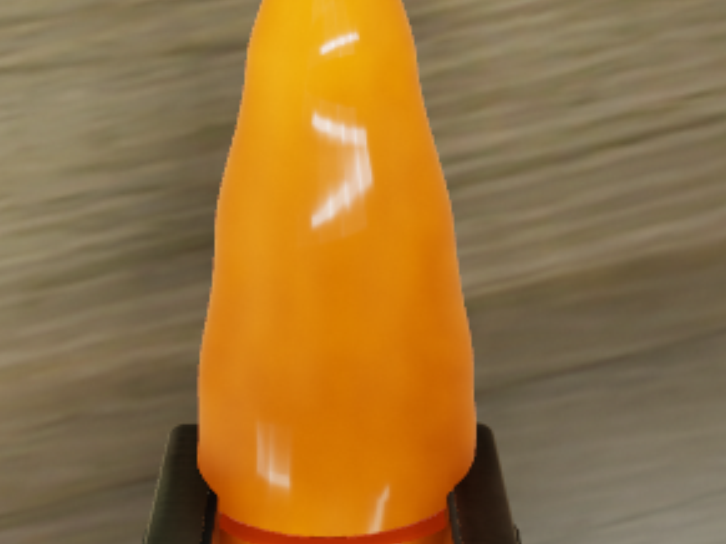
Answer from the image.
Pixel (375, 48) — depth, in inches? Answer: 5.3
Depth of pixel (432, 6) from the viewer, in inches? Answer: 7.7
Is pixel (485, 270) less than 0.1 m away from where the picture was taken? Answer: no
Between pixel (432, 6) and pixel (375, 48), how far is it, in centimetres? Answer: 6.4
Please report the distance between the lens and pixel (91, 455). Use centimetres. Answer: 22.4
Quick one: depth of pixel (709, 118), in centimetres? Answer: 20.3
